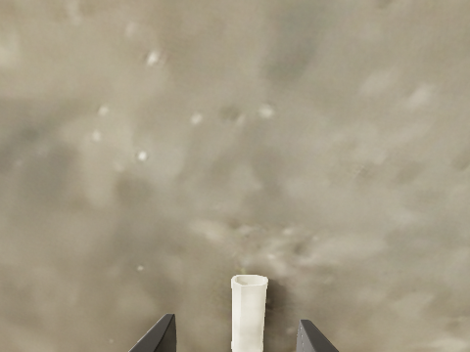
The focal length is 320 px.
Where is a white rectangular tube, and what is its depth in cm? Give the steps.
Location: (251, 333)
Endpoints: (232, 313), (264, 313)
Size in the image = 264 − 232 = 32 px
True size ≈ 1.2 cm
Distance = focal length × true size / size in the image = 320 × 1.2 / 32 = 12.0 cm
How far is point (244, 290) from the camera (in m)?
0.11
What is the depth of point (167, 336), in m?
0.09
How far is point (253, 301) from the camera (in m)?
0.11
